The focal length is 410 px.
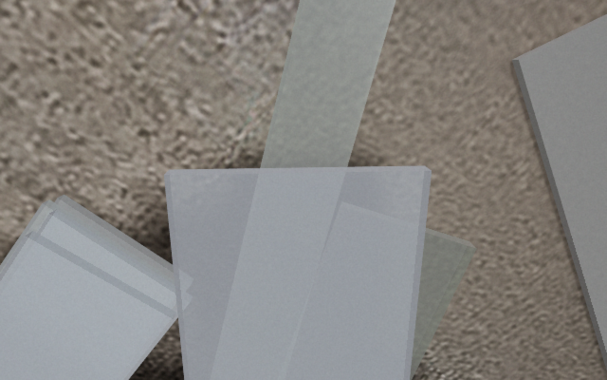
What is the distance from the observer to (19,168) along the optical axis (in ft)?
0.368

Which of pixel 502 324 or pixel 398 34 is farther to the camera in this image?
pixel 502 324

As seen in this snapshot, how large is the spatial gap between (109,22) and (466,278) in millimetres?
121

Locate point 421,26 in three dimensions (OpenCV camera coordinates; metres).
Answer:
(0.030, -0.041, 0.103)

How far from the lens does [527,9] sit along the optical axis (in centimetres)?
10.3

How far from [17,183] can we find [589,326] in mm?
176

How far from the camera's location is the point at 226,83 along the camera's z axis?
107 millimetres

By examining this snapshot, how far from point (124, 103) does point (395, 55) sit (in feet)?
0.235

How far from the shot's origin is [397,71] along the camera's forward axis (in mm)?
106

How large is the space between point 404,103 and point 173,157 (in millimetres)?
64

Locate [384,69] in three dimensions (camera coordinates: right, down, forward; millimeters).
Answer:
(21, -31, 106)

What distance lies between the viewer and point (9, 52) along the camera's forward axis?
0.104 metres

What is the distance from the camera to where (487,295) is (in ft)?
0.412

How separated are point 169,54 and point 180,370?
97 mm

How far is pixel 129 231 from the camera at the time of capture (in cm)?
11.8

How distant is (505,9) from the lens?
10.2cm

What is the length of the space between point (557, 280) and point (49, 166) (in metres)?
0.151

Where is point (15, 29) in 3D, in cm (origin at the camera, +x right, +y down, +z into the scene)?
(-7.2, -4.0, 10.2)

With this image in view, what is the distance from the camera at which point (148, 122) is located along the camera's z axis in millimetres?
109

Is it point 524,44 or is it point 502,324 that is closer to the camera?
point 524,44

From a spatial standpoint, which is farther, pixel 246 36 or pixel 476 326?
pixel 476 326
